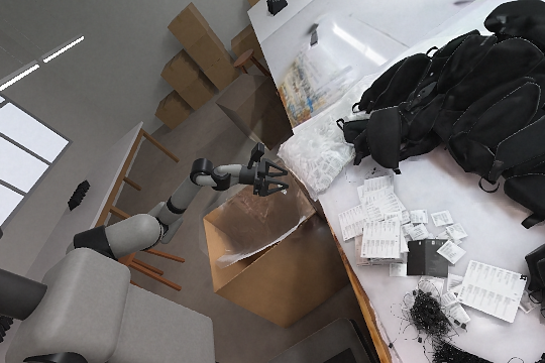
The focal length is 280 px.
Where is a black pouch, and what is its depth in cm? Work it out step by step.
Position in the image: (386, 141)
Edges: (381, 166), (389, 106)
Apparent size = sqrt((389 - 381)^2 + (166 - 106)^2) = 61 px
Actual size: about 18.5 cm
Depth = focal length * actual size / apparent size = 280 * 18.5 / 61 = 84.9 cm
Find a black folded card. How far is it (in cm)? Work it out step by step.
Position in the image: (428, 258)
Edges: (426, 239), (426, 276)
Apparent size = 276 - 239 = 37 px
Actual size: about 8.7 cm
Depth = focal length * actual size / apparent size = 280 * 8.7 / 37 = 65.8 cm
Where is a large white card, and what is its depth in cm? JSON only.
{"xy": [500, 295], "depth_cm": 53.9}
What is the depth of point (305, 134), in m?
1.18
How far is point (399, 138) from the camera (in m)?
0.83
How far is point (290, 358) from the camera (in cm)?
127.5
